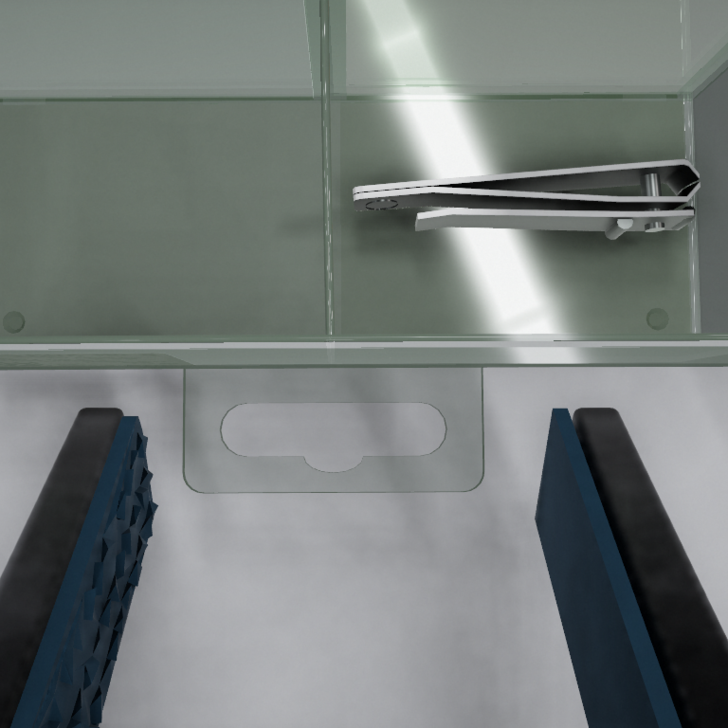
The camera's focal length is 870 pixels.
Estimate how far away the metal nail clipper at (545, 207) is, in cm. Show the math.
Physical span ≈ 4.5 cm
Edge pixels: (416, 218), (693, 195)
Span in pixels = √((693 - 416)² + (218 - 195)²) = 278 px
Depth = focal length · physical span / span in pixels = 870 · 4.5 / 278 = 14.1 cm
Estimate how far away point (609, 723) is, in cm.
9.1
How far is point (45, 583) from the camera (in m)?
0.090
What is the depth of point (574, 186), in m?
0.149
